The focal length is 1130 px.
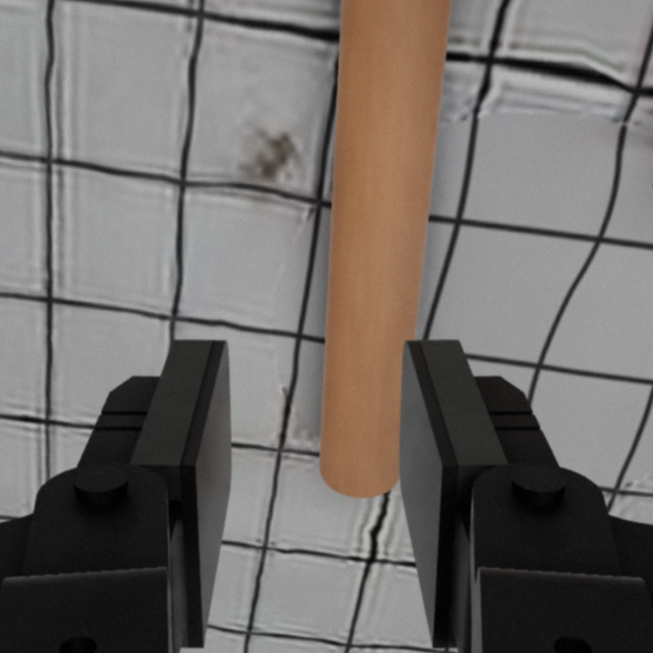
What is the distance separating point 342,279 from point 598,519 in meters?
0.213

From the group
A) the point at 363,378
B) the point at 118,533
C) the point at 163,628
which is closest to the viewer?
the point at 163,628

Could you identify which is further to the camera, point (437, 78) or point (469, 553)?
point (437, 78)

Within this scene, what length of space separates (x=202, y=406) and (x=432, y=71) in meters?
0.172

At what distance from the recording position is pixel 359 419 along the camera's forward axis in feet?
1.097

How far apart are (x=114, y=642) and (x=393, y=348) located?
248 millimetres

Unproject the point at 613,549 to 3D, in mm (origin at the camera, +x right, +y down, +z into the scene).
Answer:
(24, 19, 96)

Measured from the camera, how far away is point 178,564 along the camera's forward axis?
0.363ft

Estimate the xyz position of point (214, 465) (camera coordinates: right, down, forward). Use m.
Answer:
(-0.013, 0.016, 0.130)

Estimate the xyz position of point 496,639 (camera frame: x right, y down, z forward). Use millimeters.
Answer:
(12, 21, 76)

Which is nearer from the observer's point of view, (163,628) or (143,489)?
(163,628)

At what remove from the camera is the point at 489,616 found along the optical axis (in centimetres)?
7.9

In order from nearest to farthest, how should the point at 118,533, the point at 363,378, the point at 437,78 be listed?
the point at 118,533, the point at 437,78, the point at 363,378

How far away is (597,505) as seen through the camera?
103 mm

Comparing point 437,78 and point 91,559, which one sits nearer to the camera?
point 91,559

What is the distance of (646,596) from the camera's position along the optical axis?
0.266 ft

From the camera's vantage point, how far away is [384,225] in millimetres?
296

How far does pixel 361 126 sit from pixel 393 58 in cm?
2.0

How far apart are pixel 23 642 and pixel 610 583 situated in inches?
1.65

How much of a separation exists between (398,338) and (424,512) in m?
0.195

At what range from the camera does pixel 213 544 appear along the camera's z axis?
0.130m

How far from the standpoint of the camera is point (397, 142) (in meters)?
0.283

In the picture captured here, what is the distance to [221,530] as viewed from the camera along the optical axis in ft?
0.455
